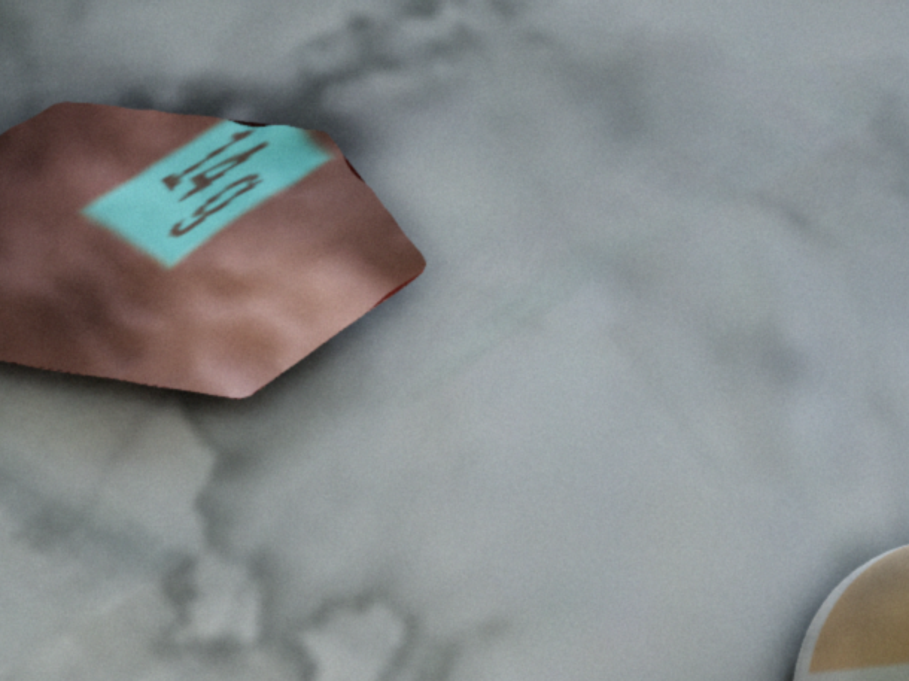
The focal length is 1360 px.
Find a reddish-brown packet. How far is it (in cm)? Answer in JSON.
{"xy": [15, 227], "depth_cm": 17.1}
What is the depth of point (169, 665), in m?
0.174
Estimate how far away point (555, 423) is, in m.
0.192
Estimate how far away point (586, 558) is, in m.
0.189
